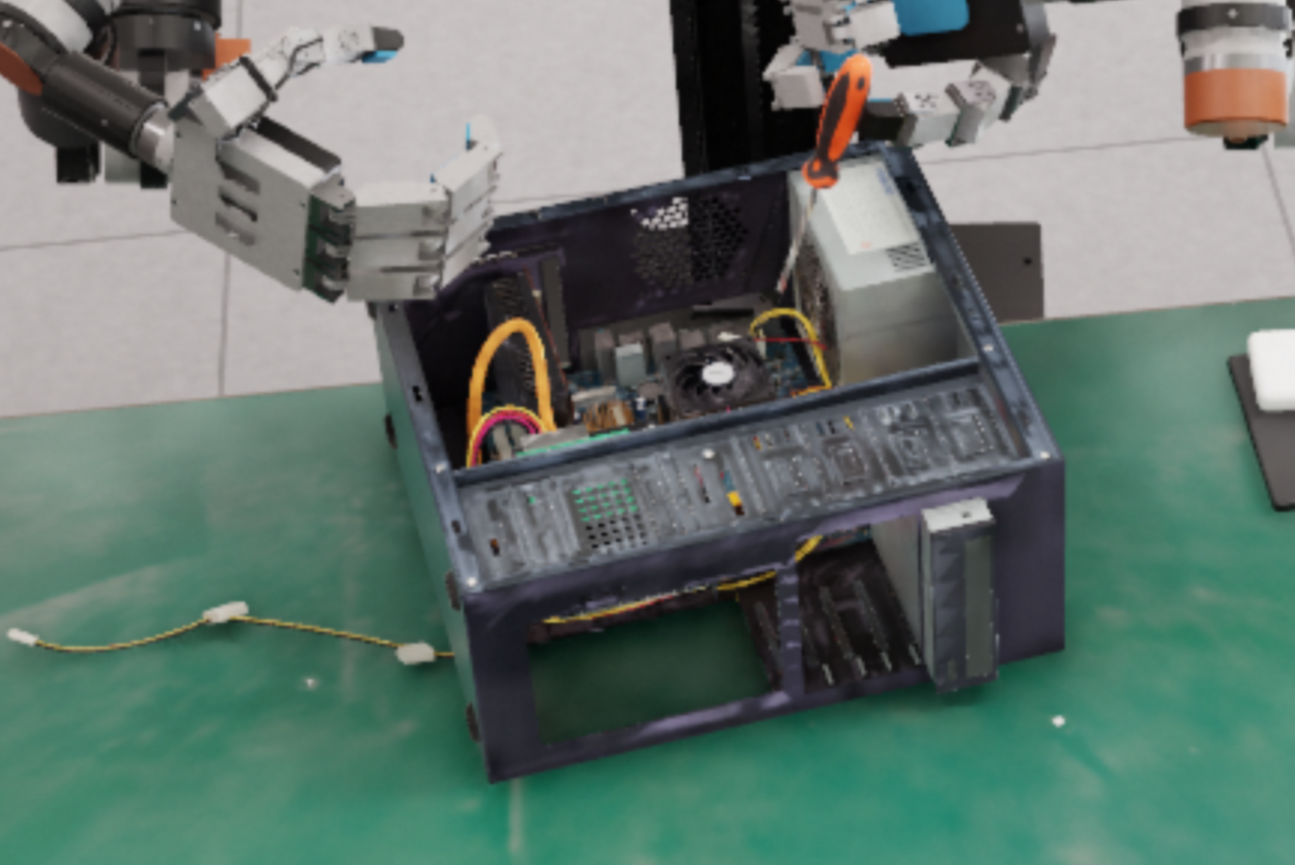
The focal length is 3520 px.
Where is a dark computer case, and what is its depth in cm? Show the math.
Location: (608, 507)
Edges: (415, 517), (1031, 389)
Size in the image = sqrt((1031 - 415)^2 + (517 - 389)^2) = 629 px
True size: about 42.3 cm
Depth = focal length * true size / size in the image = 3520 * 42.3 / 629 = 236.7 cm
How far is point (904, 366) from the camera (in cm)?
255.3
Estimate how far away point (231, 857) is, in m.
2.343
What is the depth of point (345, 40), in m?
2.381
